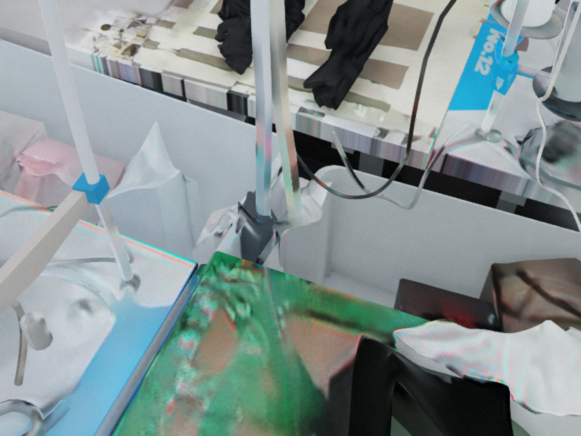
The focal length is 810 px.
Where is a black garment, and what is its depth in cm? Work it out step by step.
Position in the image: (358, 38)
Edges: (326, 35), (366, 60)
Span in pixels = √((366 − 326)² + (60 − 35)²) = 47 px
Actual span ≈ 8.6 cm
Distance = focal length × actual span ÷ span in pixels = 810 × 8.6 ÷ 47 = 148.2 cm
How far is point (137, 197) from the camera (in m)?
1.42
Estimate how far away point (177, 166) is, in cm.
168.0
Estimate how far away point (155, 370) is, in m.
1.15
